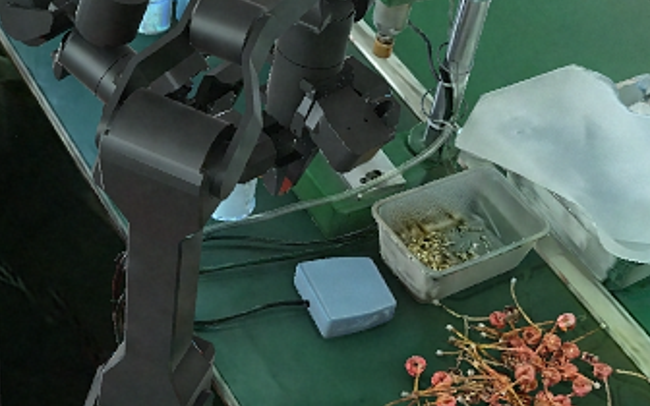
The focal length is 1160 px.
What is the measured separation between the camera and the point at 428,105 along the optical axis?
4.703 ft

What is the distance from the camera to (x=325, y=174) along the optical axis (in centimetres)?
124.6

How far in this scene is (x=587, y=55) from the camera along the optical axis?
1596mm

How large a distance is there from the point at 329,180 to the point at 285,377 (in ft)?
0.791

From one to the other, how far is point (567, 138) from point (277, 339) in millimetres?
408

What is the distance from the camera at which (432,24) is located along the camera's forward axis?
158.0 cm

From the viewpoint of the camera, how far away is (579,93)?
4.384 ft

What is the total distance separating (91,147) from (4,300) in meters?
0.841

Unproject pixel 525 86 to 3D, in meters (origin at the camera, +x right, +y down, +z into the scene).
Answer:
(0.231, -0.135, 1.326)

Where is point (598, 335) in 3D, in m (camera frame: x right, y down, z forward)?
(0.291, 0.141, 1.205)

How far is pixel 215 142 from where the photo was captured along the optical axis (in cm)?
69.9

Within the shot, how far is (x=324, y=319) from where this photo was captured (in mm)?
1125

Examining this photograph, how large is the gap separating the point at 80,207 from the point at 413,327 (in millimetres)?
1197

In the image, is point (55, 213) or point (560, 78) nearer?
point (560, 78)

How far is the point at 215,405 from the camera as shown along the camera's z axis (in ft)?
6.387
